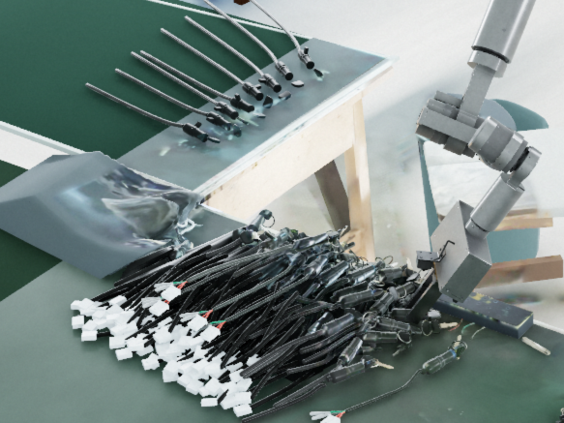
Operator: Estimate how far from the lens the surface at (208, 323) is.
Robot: 3.30 metres.
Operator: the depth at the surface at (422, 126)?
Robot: 3.53 metres.
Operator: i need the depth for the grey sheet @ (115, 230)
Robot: 3.65 metres.
